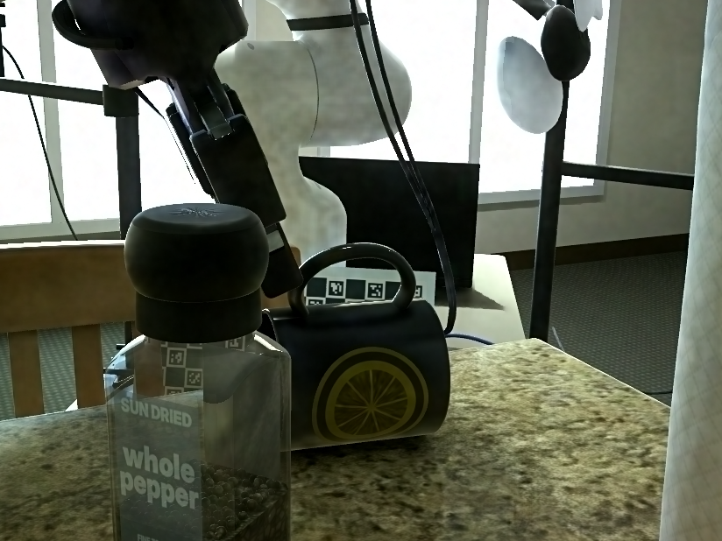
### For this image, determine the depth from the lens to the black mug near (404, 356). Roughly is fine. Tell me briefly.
0.52 m.

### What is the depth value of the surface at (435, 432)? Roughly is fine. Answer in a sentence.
It's 0.55 m away.

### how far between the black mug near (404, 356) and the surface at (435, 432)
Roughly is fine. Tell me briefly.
About 0.06 m apart.

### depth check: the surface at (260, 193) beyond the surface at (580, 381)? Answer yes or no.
No

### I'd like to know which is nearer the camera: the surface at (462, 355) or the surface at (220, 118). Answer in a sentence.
The surface at (220, 118) sits closer.

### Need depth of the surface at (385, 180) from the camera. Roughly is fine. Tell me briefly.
Somewhere near 1.62 m.

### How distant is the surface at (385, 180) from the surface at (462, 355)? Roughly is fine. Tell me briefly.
approx 0.95 m

